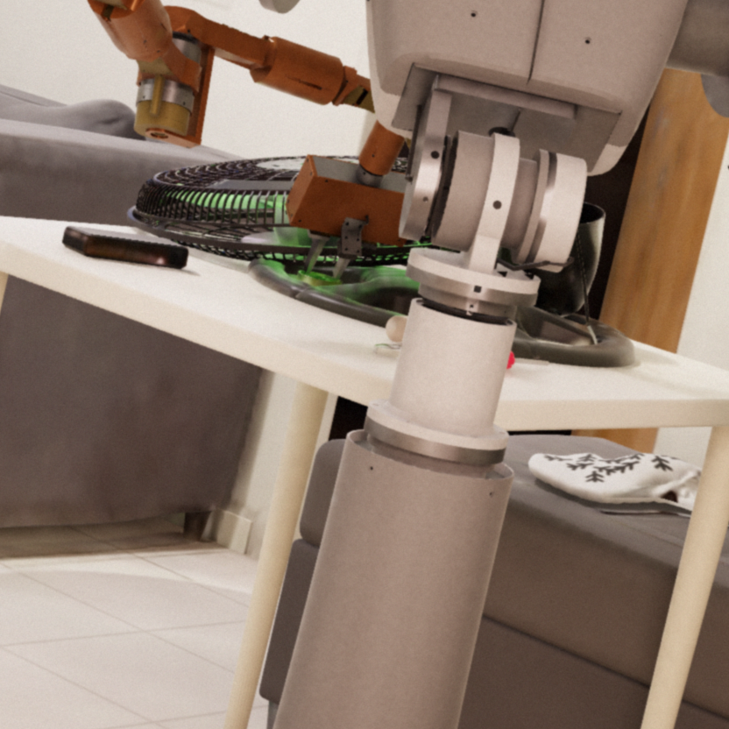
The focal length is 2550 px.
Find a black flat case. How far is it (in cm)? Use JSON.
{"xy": [108, 242], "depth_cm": 308.1}
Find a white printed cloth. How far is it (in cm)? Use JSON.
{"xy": [649, 472], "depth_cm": 390.4}
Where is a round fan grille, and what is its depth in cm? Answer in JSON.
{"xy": [272, 170], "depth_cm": 341.4}
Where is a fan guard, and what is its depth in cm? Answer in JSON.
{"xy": [263, 242], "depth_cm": 349.8}
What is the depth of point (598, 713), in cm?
359.6
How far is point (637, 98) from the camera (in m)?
2.356
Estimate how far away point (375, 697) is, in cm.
234.7
